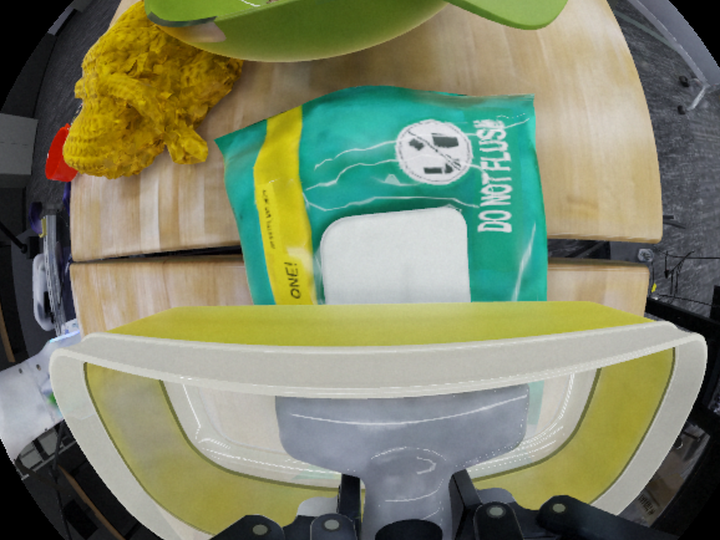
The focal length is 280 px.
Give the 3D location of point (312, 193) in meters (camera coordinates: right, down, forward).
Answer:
(-0.020, -0.031, 0.110)

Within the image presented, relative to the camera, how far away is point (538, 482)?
97 mm

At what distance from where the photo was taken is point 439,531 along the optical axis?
5.8 cm

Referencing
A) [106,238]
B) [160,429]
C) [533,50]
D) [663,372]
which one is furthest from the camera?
[106,238]

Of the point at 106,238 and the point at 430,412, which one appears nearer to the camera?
the point at 430,412

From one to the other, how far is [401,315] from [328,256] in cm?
4.6

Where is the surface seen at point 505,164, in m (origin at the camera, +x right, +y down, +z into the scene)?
(0.061, -0.045, 0.101)

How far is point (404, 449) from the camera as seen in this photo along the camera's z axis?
2.88 inches

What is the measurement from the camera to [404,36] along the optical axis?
13.4 centimetres

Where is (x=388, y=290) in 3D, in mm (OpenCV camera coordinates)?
(11, 8, 113)

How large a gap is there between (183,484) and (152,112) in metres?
0.21

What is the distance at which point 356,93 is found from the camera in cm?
10.9

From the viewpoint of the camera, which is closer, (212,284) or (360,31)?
(360,31)

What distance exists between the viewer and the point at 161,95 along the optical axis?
0.12 m

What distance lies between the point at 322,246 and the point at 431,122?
0.07 m

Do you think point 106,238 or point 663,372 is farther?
point 106,238

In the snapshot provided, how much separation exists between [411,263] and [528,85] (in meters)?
0.14

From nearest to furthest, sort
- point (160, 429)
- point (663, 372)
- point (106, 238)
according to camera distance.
1. point (663, 372)
2. point (160, 429)
3. point (106, 238)

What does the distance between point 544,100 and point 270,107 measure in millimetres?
176

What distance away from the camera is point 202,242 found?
0.17 meters

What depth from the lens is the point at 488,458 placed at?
2.77 inches

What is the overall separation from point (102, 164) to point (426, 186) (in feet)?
0.71

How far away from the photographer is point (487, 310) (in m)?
0.08
